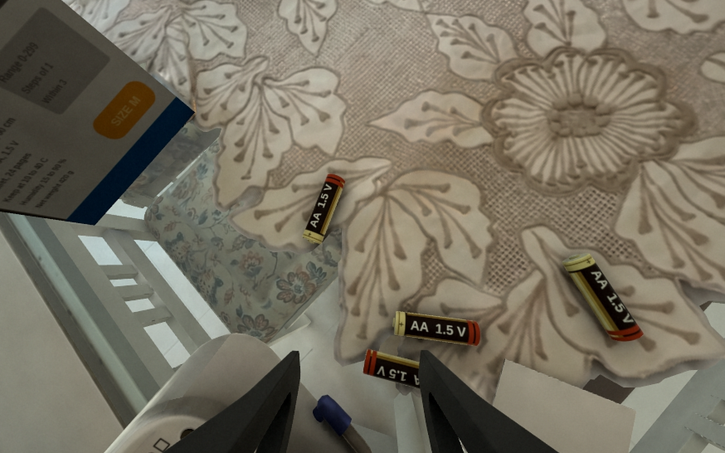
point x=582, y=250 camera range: 7in.
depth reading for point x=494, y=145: 7in.
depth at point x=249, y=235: 7in.
